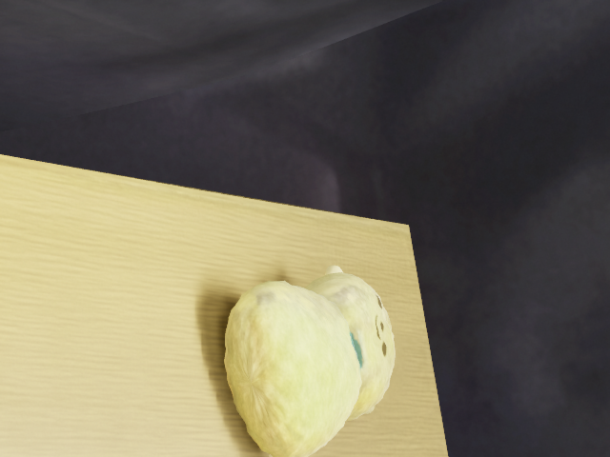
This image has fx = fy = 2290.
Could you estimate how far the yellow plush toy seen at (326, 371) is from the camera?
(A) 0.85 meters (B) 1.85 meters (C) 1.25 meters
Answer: (B) 1.85 meters
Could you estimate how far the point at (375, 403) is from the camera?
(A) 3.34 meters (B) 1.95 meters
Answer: (B) 1.95 meters
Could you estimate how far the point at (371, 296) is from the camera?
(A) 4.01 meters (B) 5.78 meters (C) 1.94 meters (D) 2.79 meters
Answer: (C) 1.94 meters
